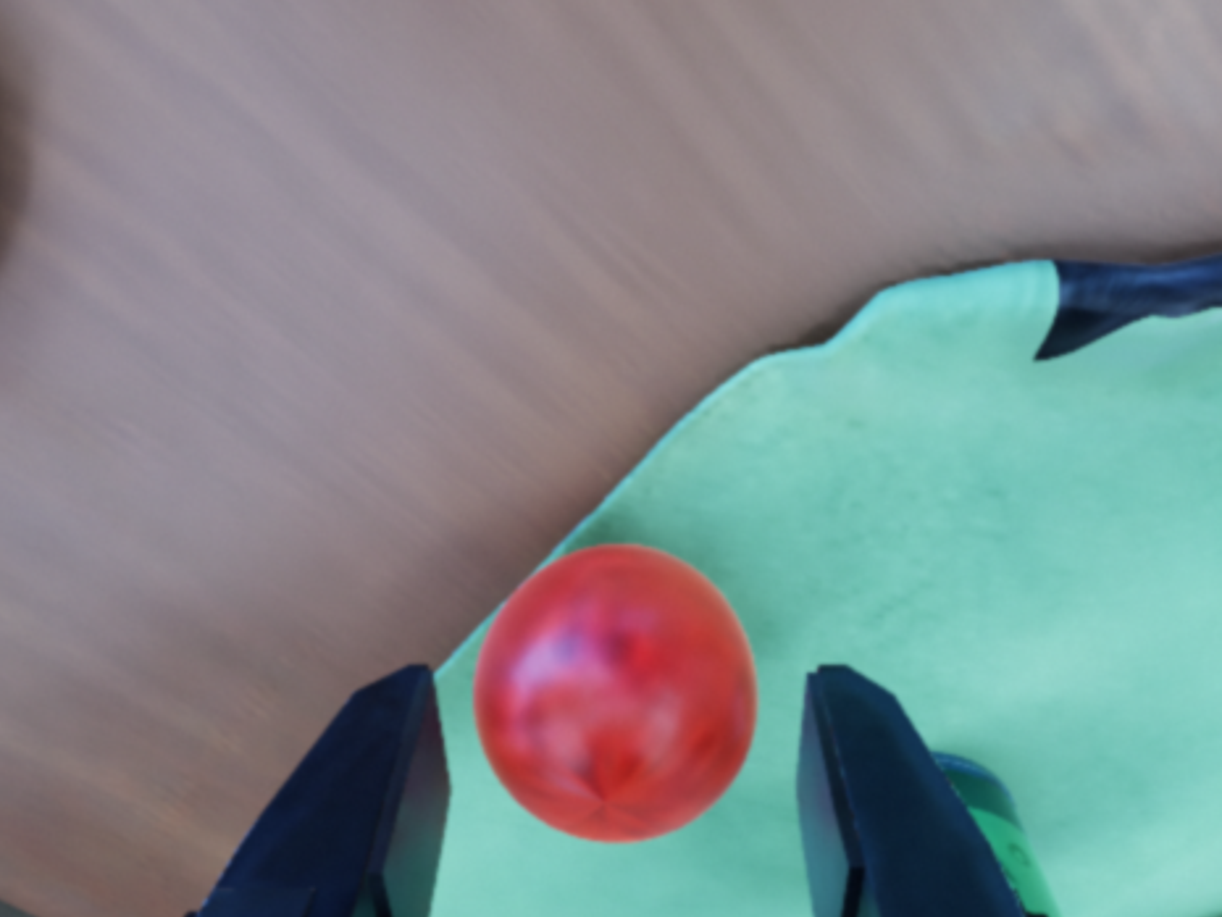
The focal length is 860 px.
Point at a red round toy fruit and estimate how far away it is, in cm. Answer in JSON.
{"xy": [582, 668], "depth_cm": 11.4}
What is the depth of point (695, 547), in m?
0.150
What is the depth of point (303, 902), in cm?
8.6
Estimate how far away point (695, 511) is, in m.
0.147
